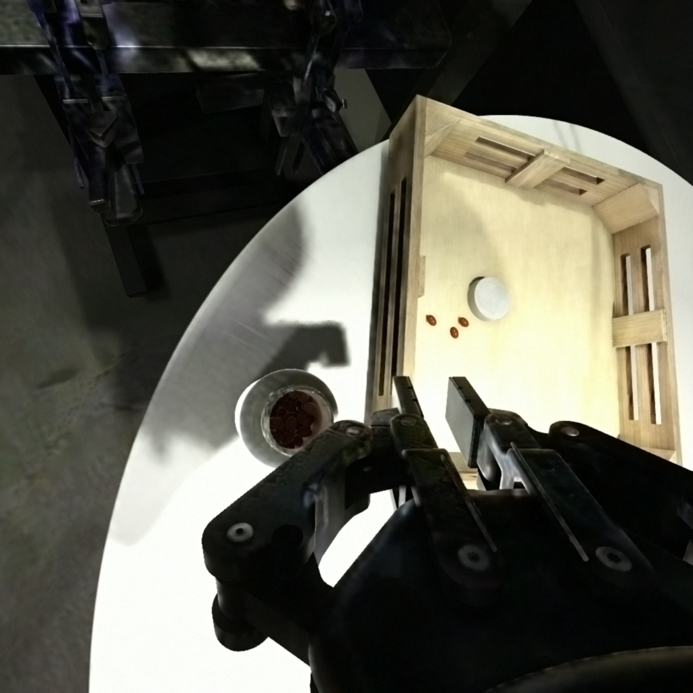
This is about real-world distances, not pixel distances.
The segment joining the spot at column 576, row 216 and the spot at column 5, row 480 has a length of 1438 mm.
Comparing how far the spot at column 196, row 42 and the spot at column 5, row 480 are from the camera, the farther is the spot at column 5, row 480.
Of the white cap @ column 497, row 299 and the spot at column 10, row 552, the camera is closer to the white cap @ column 497, row 299.
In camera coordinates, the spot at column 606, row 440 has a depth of 113 mm.
